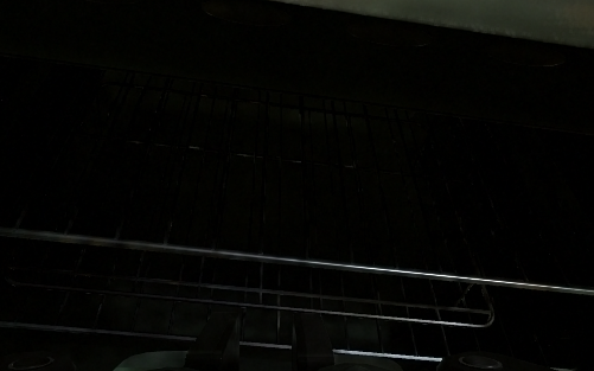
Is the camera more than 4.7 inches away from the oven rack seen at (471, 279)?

yes

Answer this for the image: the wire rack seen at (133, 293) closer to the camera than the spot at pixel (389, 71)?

no

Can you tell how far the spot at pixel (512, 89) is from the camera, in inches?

7.3 inches

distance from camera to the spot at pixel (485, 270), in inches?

23.0 inches

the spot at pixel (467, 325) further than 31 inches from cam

no

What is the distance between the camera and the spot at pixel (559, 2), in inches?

3.8 inches

